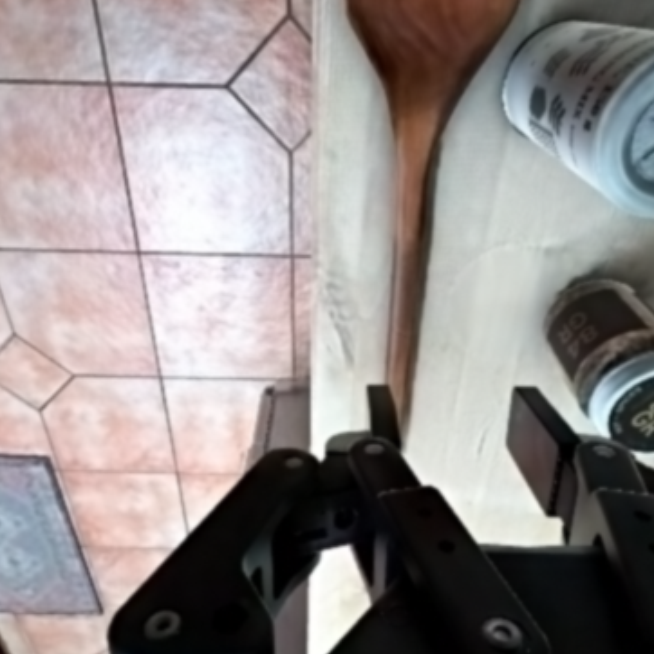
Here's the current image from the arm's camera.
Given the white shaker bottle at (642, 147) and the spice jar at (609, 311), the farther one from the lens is the spice jar.
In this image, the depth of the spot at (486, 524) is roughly 41.5 cm.
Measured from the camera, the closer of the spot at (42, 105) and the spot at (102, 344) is the spot at (42, 105).
